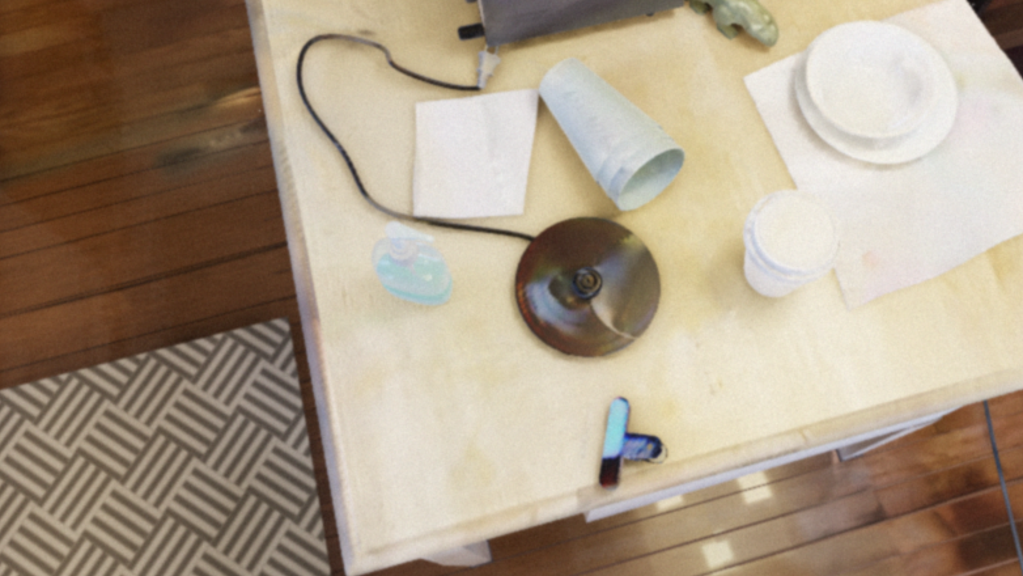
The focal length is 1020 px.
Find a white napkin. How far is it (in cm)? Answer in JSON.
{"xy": [458, 149], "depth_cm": 109.9}
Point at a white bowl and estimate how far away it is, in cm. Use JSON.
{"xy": [843, 67], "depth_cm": 112.2}
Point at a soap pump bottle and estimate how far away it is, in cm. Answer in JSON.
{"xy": [415, 266], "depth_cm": 94.6}
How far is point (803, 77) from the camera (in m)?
1.104
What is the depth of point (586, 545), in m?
1.785
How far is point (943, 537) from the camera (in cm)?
177.4
